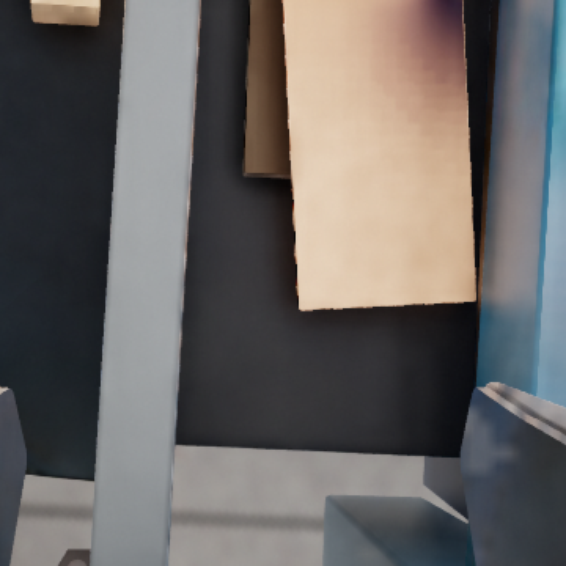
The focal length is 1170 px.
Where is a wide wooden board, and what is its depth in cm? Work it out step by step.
Location: (403, 55)
Edge pixels: (291, 155), (469, 147)
Span in the image = √((469 - 291)² + (155 - 147)²) = 178 px
Real span ≈ 6.1 cm
Depth = focal length · real span / span in the image = 1170 · 6.1 / 178 = 40.1 cm
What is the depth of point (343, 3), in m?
0.40
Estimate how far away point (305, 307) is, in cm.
39.9
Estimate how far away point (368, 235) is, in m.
0.40
